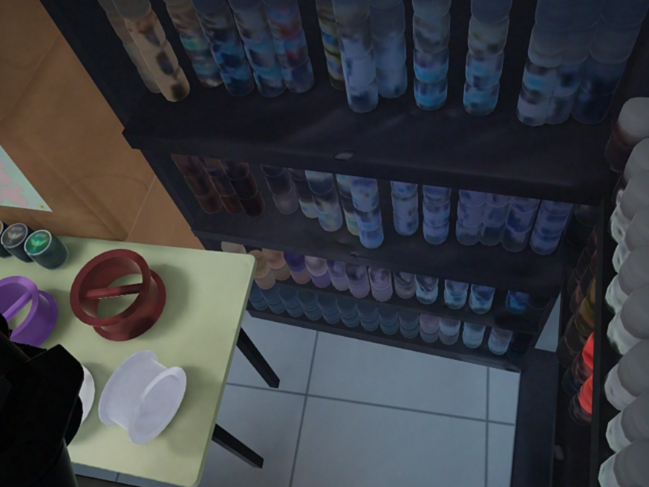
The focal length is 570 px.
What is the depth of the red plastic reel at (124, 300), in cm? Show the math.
Physical size ~ 16.3 cm
Edges: (84, 265), (153, 324)
Size in pixels = sqrt((153 - 84)**2 + (324 - 265)**2) = 91 px
Distance from the camera = focal length * physical size / size in pixels = 570 * 16.3 / 91 = 102.1 cm
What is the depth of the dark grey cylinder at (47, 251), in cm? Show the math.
Physical size ~ 8.3 cm
Edges: (31, 234), (62, 266)
Size in pixels = sqrt((62 - 31)**2 + (266 - 234)**2) = 45 px
Distance from the camera = focal length * physical size / size in pixels = 570 * 8.3 / 45 = 105.1 cm
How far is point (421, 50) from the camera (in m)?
0.83
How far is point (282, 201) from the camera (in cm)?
126.5
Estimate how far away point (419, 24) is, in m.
0.80
